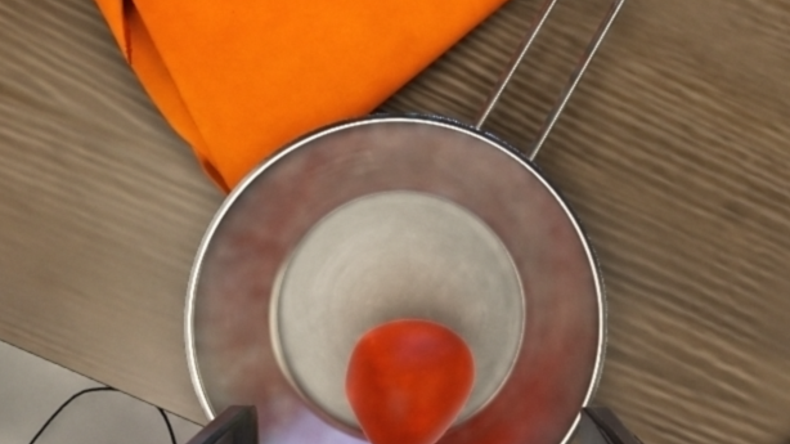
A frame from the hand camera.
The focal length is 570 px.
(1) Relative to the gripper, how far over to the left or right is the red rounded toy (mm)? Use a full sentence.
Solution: The sideways correction needed to align the end effector with the red rounded toy is 11 mm left.
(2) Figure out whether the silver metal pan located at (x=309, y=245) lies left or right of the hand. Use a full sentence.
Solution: Relative to my fingers, the silver metal pan located at (x=309, y=245) is on my left.
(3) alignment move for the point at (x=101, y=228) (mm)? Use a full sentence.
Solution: In the wrist camera view, aligning the jaws with the point at (x=101, y=228) takes a move of 118 mm left and 50 mm up.
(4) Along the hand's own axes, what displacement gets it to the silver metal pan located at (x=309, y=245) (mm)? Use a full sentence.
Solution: The gripper should go 42 mm left, 44 mm up and 69 mm forward.
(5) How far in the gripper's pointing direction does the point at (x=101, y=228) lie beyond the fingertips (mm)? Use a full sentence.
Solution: Counting only the direction the gripper points, the point at (x=101, y=228) is ahead of the jaw tips by 70 mm.
